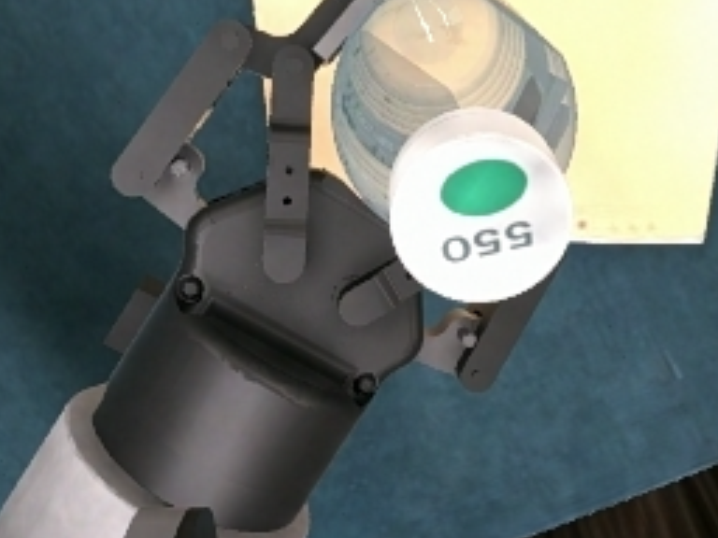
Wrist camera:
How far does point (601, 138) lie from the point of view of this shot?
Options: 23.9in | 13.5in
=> 13.5in
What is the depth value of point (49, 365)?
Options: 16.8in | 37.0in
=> 16.8in
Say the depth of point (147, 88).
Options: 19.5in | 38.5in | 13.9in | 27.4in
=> 13.9in
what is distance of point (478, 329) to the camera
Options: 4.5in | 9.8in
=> 9.8in
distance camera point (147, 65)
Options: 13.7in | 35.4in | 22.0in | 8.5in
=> 13.7in
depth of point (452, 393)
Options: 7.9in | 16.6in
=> 16.6in
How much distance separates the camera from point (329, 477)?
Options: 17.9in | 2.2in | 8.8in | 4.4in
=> 17.9in
